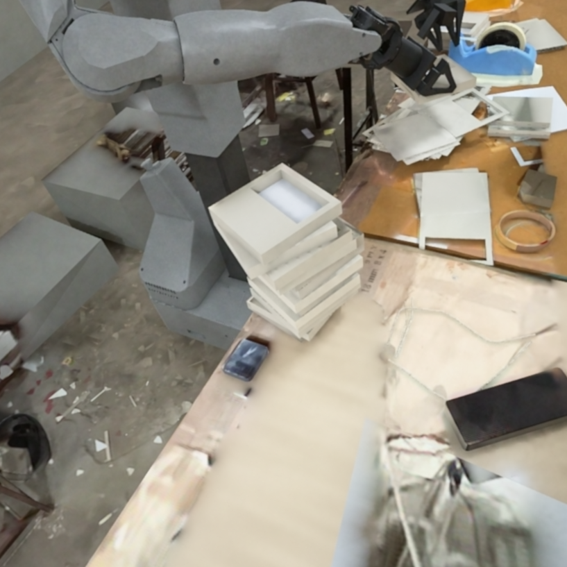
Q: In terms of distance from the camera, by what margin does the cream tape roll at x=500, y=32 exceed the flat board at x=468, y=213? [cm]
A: about 22.9 cm
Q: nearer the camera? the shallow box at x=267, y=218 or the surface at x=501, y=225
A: the shallow box at x=267, y=218
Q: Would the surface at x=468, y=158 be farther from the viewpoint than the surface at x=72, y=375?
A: no
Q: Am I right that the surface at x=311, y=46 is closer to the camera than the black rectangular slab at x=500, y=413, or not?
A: no
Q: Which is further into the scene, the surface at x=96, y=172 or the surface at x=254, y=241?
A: the surface at x=96, y=172
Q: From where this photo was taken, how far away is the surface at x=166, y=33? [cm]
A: about 71.1 cm
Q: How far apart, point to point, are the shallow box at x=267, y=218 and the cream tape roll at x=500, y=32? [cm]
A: about 88.7 cm
